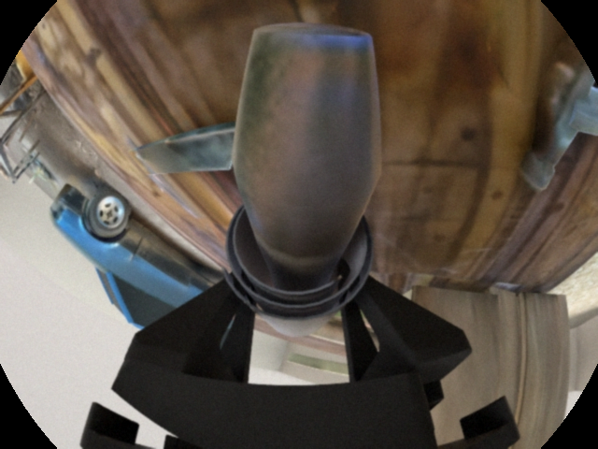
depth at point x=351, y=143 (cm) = 4
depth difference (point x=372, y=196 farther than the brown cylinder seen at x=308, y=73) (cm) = 15
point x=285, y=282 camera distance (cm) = 10
